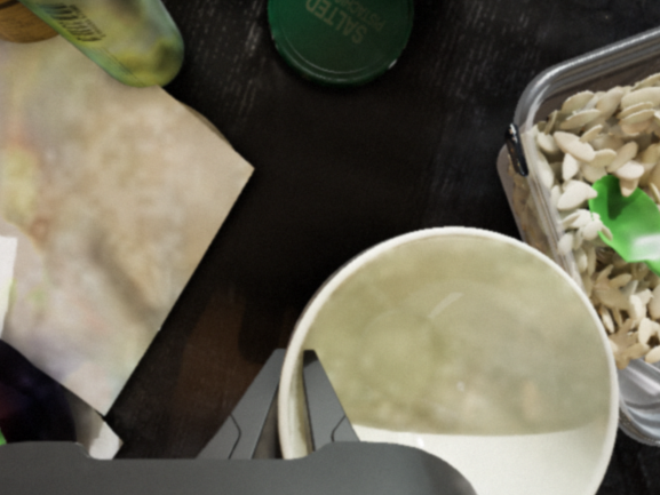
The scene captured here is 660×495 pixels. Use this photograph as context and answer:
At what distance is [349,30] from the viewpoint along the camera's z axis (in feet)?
0.72

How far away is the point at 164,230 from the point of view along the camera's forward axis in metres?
0.22

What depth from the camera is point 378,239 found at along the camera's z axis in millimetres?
233

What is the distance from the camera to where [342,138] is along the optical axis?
229 mm

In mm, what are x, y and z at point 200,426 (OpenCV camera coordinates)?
(-80, 111, 230)

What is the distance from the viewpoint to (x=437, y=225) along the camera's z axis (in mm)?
235

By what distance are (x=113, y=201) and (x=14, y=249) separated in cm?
6.3

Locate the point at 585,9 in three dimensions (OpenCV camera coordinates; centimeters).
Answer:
(15.9, -14.9, 23.7)

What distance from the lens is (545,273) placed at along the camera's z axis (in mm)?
130

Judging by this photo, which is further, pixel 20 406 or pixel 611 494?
pixel 611 494

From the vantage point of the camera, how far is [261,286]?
229mm

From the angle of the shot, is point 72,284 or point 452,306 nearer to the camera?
point 452,306

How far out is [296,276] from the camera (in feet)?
0.76

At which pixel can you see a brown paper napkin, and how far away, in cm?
(71, 268), 21.6 cm

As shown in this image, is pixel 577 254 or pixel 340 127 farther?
pixel 340 127

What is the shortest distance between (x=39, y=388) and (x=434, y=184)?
0.852 ft

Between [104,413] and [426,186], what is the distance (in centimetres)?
23.6

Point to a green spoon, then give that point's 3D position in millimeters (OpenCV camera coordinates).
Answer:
(647,232), at (164, -8, 198)

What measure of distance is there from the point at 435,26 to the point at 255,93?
0.12 metres
